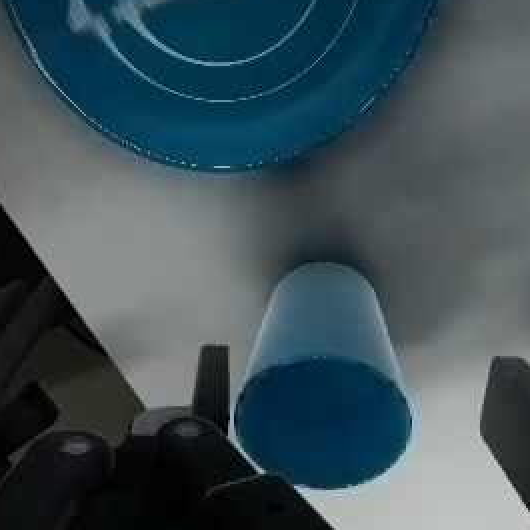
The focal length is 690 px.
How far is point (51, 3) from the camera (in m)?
0.162
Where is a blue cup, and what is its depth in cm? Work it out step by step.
Location: (291, 427)
Edge pixels: (282, 280), (341, 487)
Apparent span = sqrt((341 - 282)^2 + (487 - 280)^2) = 215 px
True span ≈ 5.7 cm
Distance from the camera = focal length * true span / apparent span = 690 * 5.7 / 215 = 18.3 cm
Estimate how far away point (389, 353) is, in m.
0.163
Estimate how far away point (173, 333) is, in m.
0.215
